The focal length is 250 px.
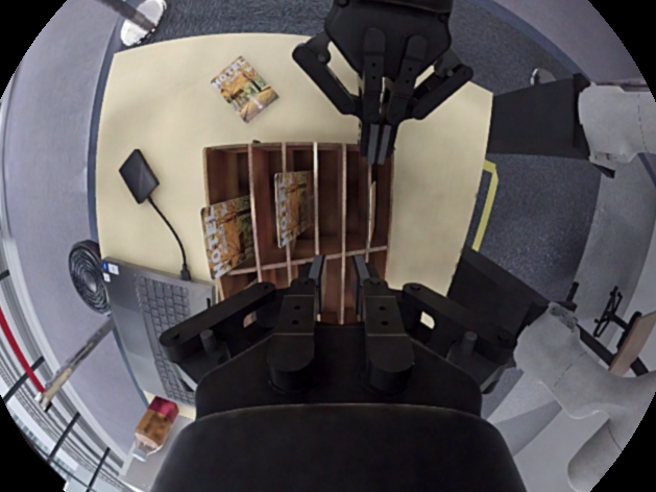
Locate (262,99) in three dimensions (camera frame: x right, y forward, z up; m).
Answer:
(-0.081, 0.261, 0.180)

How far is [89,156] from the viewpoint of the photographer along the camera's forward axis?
0.87 metres

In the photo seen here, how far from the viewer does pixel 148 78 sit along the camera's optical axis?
0.767 feet

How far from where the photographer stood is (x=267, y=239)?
22.6cm

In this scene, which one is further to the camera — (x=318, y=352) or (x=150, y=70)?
(x=150, y=70)

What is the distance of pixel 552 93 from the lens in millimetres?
301

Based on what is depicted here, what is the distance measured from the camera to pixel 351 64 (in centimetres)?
12.7

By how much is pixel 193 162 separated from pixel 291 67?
6.95 inches

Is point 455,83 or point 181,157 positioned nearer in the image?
point 455,83

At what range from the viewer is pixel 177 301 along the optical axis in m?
0.33

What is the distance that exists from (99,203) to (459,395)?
0.49 metres

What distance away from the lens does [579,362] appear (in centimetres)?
24.4

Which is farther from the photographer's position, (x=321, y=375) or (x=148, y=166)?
(x=148, y=166)

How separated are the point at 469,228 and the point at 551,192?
2.282 ft

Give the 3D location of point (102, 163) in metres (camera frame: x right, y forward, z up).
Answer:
(-0.364, 0.266, 0.135)

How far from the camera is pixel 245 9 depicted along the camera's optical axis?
28.39 inches

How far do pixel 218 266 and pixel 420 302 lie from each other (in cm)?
14.2
